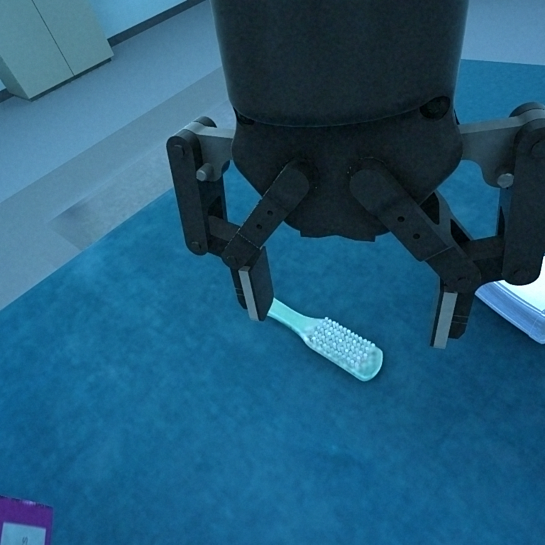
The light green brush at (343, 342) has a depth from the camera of 32.7 centimetres.
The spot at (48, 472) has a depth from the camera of 31.6 centimetres.
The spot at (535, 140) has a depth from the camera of 11.1 centimetres.
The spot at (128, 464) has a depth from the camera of 30.7 centimetres.
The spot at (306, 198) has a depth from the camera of 14.8 centimetres.
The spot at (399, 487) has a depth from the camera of 26.1 centimetres.
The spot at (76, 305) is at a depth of 44.2 centimetres.
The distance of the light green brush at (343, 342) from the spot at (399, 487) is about 11.3 centimetres.
